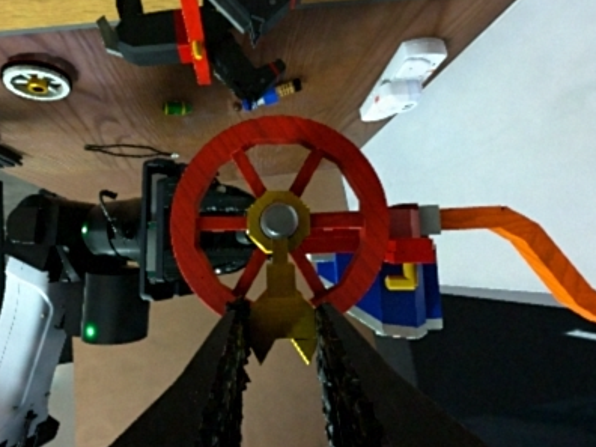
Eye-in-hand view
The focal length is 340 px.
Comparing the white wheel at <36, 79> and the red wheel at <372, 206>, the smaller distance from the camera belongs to the red wheel.
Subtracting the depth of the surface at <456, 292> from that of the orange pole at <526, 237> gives -20.8 inches.
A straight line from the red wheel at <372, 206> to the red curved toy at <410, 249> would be 1.2 inches long.
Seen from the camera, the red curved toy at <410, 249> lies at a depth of 5.3 inches.
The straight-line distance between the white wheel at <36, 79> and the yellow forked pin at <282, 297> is 17.4 inches.
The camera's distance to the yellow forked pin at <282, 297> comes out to 3.7 inches.
